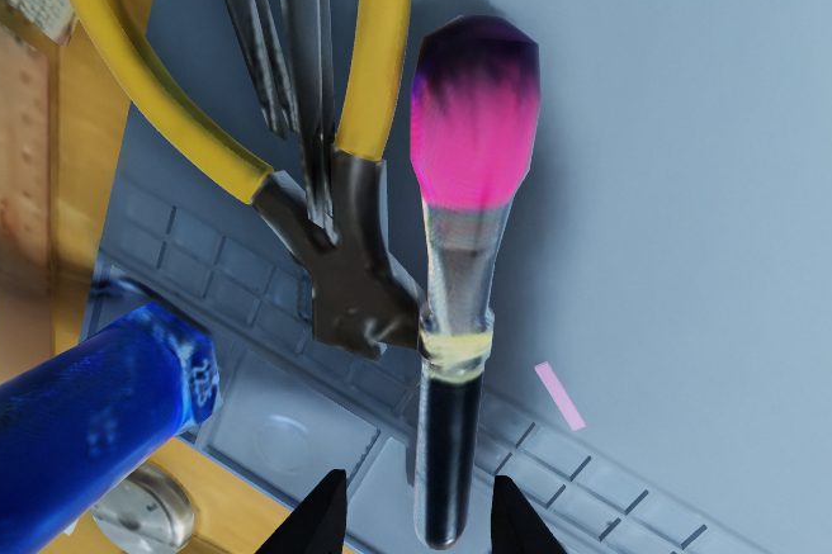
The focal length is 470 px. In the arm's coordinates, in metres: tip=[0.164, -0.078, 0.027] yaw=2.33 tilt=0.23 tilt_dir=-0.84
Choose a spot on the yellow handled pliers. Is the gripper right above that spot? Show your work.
Yellow handled pliers: at (364, 306)
Spot straight below the gripper: (427, 472)
Offset right in the picture ≈ -0.018 m
Offset up in the picture ≈ 0.036 m
Picture right, in the arm's axes = (cos(yaw), sin(yaw)) = (cos(2.33), sin(2.33)) = (-0.688, 0.725)
Picture up, in the arm's axes = (-sin(yaw), cos(yaw)) = (-0.725, -0.688)
Move = offset right · picture right + offset up · picture up = -0.018 · (-0.688, 0.725) + 0.036 · (-0.725, -0.688) = (-0.014, -0.038) m
Target = tip + move = (0.164, -0.078) + (-0.014, -0.038) = (0.150, -0.116) m
Distance to move = √((-0.014)² + (-0.038)²) = 0.040 m
Lined up (within 0.02 m)? 0.040 ≥ 0.02, so no
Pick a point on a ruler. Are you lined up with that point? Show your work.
Ruler: at (9, 179)
Spot straight below the gripper: (427, 472)
Offset right in the picture ≈ -0.127 m
Offset up in the picture ≈ 0.056 m
Picture right, in the arm's axes = (cos(yaw), sin(yaw)) = (cos(2.33), sin(2.33)) = (-0.688, 0.725)
Picture up, in the arm's axes = (-sin(yaw), cos(yaw)) = (-0.725, -0.688)
Move = offset right · picture right + offset up · picture up = -0.127 · (-0.688, 0.725) + 0.056 · (-0.725, -0.688) = (0.047, -0.131) m
Target = tip + move = (0.164, -0.078) + (0.047, -0.131) = (0.211, -0.209) m
Distance to move = √(0.047² + (-0.131)²) = 0.139 m
Lined up (within 0.02 m)? 0.139 ≥ 0.02, so no
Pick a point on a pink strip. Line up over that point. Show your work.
Pink strip: at (575, 424)
Spot straight below the gripper: (427, 472)
Offset right in the picture ≈ 0.032 m
Offset up in the picture ≈ 0.011 m
Picture right, in the arm's axes = (cos(yaw), sin(yaw)) = (cos(2.33), sin(2.33)) = (-0.688, 0.725)
Picture up, in the arm's axes = (-sin(yaw), cos(yaw)) = (-0.725, -0.688)
Move = offset right · picture right + offset up · picture up = 0.032 · (-0.688, 0.725) + 0.011 · (-0.725, -0.688) = (-0.030, 0.016) m
Target = tip + move = (0.164, -0.078) + (-0.030, 0.016) = (0.134, -0.062) m
Distance to move = √((-0.030)² + 0.016²) = 0.034 m
Lined up before moving (within 0.02 m)? 0.034 ≥ 0.02, so no
